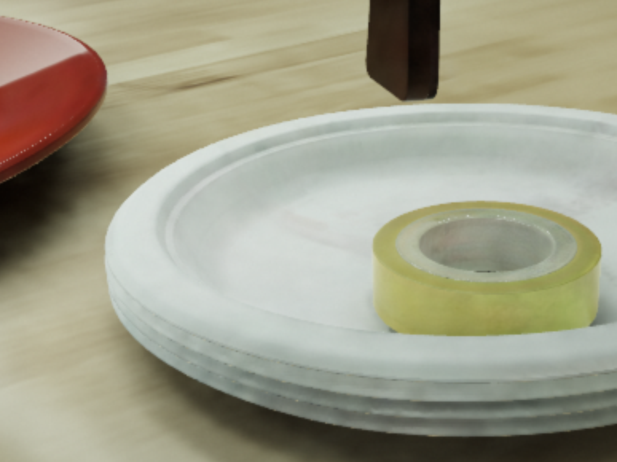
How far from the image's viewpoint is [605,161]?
30.6cm

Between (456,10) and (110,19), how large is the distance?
0.156 m

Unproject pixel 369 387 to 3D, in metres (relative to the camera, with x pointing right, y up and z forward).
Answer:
(0.010, -0.026, 0.201)

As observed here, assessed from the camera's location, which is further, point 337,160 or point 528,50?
point 528,50

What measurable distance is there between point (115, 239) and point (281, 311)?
39 millimetres

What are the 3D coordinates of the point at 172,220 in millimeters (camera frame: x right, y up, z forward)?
(-31, 2, 270)

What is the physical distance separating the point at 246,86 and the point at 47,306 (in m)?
0.176

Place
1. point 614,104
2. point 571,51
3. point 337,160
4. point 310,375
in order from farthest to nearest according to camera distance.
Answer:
point 571,51
point 614,104
point 337,160
point 310,375

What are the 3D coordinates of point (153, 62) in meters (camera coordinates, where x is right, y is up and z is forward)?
(-0.061, 0.067, 0.469)

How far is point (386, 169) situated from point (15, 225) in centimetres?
10.2

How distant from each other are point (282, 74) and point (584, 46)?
0.118 m

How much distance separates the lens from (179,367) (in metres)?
0.224

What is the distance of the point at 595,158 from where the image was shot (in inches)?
12.11

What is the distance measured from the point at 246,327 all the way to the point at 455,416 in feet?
0.131

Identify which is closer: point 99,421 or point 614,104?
point 99,421

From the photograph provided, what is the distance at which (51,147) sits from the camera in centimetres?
30.6

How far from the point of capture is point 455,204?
10.23 inches

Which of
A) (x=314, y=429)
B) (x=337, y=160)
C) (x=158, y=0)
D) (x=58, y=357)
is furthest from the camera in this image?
(x=158, y=0)

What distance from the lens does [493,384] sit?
198 mm

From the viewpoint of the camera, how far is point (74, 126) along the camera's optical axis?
1.043 feet

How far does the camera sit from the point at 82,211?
33.0cm

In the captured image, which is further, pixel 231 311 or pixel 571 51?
pixel 571 51

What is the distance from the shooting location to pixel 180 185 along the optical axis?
0.935 ft
